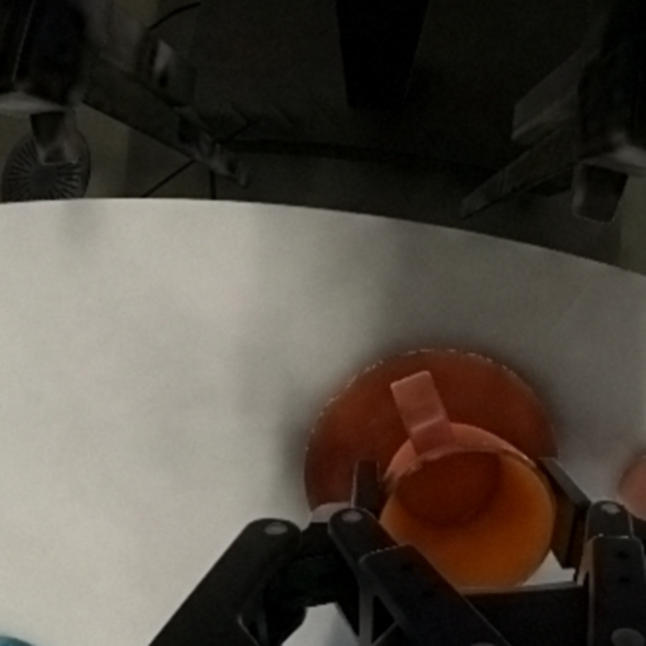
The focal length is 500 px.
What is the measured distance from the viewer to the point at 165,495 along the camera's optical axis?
0.197m

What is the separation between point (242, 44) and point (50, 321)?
0.566 m

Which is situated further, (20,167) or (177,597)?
(20,167)

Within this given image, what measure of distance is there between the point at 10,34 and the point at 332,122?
1.792 ft

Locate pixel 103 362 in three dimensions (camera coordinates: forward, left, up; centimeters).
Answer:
(19.2, 9.0, -1.3)

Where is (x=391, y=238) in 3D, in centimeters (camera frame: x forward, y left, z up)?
(17.7, -2.4, 3.1)

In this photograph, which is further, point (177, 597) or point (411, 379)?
point (177, 597)

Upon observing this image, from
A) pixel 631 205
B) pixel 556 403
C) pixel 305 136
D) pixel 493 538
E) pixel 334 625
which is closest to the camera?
pixel 493 538

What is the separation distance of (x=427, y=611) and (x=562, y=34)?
74.9 cm

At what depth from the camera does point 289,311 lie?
0.183 m

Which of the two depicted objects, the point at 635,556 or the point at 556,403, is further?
the point at 556,403

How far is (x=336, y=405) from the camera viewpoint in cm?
17.6

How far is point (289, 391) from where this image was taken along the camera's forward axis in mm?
187

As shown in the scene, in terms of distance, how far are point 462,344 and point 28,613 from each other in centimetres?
27.1

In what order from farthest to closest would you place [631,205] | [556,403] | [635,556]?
[631,205] > [556,403] > [635,556]

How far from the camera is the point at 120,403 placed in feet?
0.635

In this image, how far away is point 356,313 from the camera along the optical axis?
18.1cm

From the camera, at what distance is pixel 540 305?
6.89 inches

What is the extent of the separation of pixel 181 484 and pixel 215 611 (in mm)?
124

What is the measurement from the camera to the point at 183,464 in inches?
7.65

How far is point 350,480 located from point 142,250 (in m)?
0.120

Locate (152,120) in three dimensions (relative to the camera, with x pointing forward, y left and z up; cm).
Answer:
(21.9, 8.1, 9.9)

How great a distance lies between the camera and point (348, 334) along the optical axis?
18.2 cm
